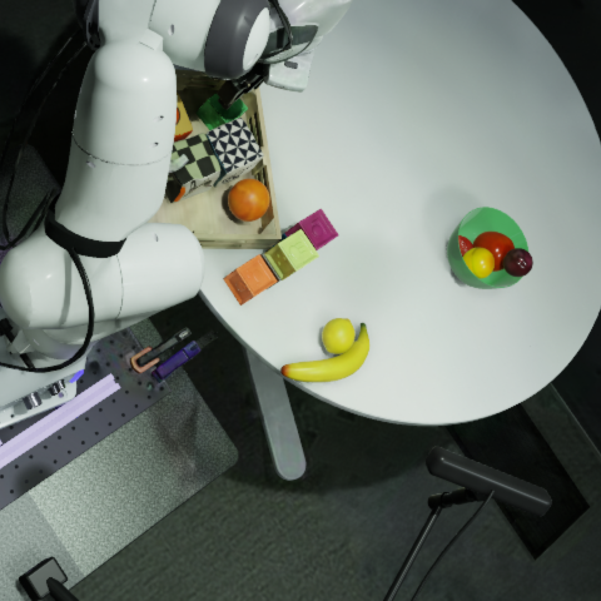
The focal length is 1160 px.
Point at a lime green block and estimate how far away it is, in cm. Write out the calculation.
Pixel: (297, 247)
Opposite edges: (273, 267), (310, 242)
Span in pixels = sqrt((310 - 273)**2 + (267 - 242)**2) = 45 px
Physical span ~ 7.4 cm
Depth = focal length * physical span / span in pixels = 1160 * 7.4 / 45 = 190.8 cm
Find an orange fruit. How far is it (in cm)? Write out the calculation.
Pixel: (256, 198)
Opposite edges: (248, 179), (248, 221)
Span in pixels = 221 - 179 = 42 px
Physical span ~ 6.9 cm
Depth = focal length * physical span / span in pixels = 1160 * 6.9 / 42 = 190.6 cm
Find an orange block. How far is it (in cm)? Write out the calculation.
Pixel: (243, 278)
Opposite edges: (231, 291), (267, 267)
Span in pixels = sqrt((267 - 231)**2 + (291 - 267)**2) = 43 px
Physical span ~ 7.3 cm
Depth = focal length * physical span / span in pixels = 1160 * 7.3 / 43 = 196.9 cm
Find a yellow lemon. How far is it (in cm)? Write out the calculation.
Pixel: (343, 334)
Opposite edges: (338, 318), (338, 354)
Span in pixels = 354 - 318 = 36 px
Physical span ~ 6.0 cm
Depth = focal length * physical span / span in pixels = 1160 * 6.0 / 36 = 193.3 cm
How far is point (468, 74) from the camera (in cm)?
225.8
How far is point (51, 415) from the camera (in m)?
1.653
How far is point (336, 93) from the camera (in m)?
2.114
